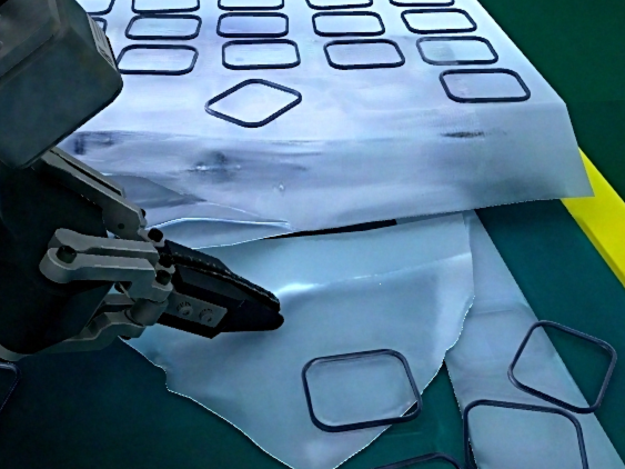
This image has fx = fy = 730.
Prompt: Checking: how far is point (73, 121) from the dark frame ring @ (294, 92)?
A) 8.8 cm B) 38.4 cm C) 18.4 cm
Response: C

Prompt: Depth estimate for the white paper strip @ (477, 358), please.
A) 53.2 cm B) 29.8 cm
Response: B

Prompt: The dark frame ring @ (294, 92) or point (581, 110): which one is farther away from the camera?
A) the dark frame ring @ (294, 92) B) point (581, 110)
Response: B

Prompt: Find the depth of point (217, 190).
A) 112.7 cm B) 35.8 cm C) 63.5 cm
Response: B

Prompt: Point (73, 302) — depth?
A) 21.6 cm B) 11.5 cm C) 76.5 cm D) 40.6 cm
Response: A

Prompt: Identify whichever of point (73, 121) and point (417, 167) lies farther from the camera.
A) point (73, 121) B) point (417, 167)
Response: B

